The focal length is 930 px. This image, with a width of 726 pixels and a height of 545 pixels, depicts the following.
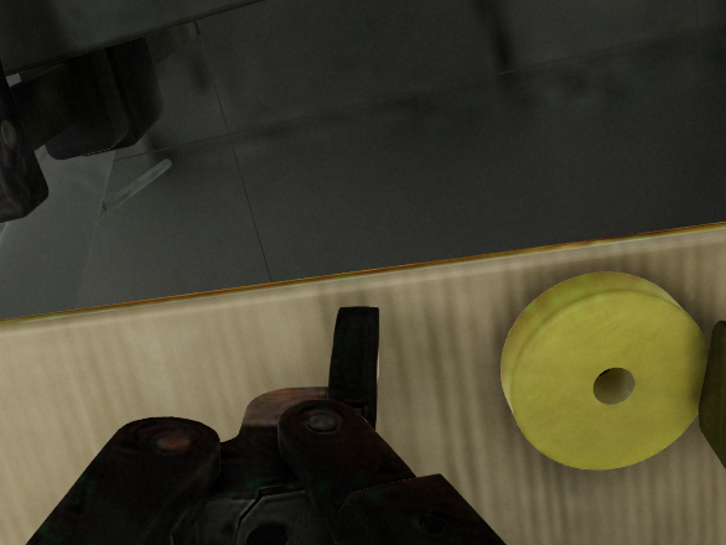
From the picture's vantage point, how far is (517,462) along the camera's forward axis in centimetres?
18.7

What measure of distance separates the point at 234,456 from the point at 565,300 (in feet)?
0.23

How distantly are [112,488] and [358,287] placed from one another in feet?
0.26

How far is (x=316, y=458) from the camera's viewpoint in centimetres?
11.1

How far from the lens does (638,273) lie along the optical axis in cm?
17.1

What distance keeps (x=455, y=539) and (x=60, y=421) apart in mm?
120

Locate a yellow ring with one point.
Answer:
(622, 415)

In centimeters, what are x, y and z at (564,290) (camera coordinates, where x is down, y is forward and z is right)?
(0.3, 16.6, 3.6)

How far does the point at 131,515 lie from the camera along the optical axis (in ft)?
0.33

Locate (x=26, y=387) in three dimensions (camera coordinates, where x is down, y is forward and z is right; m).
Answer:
(0.023, 0.184, -0.067)

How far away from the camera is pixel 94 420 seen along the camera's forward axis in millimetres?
187

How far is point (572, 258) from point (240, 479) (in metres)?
0.08

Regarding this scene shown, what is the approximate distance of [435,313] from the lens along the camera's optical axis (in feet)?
0.58

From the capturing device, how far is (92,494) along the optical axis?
0.336 feet

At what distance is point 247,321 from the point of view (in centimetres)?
17.7
